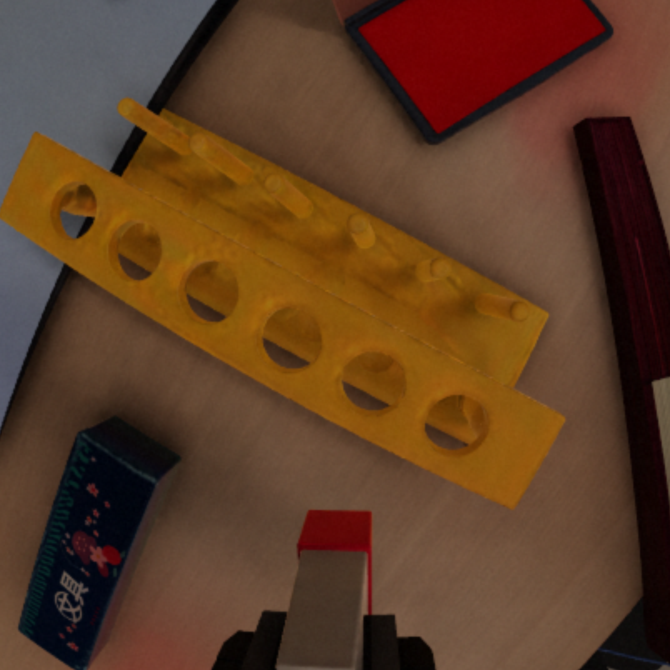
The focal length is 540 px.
Range to the surface at column 119, row 202? 17.7 cm or so.
Between the yellow test tube rack at column 469, row 352 and the surface at column 505, row 434, which is at greater depth? Looks like the yellow test tube rack at column 469, row 352.
If I'm looking through this camera, how far away is the dark blue box at column 117, row 485? About 24.3 cm from the camera.
Next: the surface at column 104, row 567 or the surface at column 165, row 277, which is closer to the camera? Going with the surface at column 165, row 277.
How far does the dark red folding fan at column 665, row 429 lie from the point of view of this shot? The depth is 23.3 cm.
How long would a straight line from the yellow test tube rack at column 469, row 352 to the dark blue box at column 117, row 485 be? 18.1 cm or so.
How much distance lies between the surface at column 505, row 434 and the dark red folding fan at column 665, row 429, point to point? About 12.5 cm.
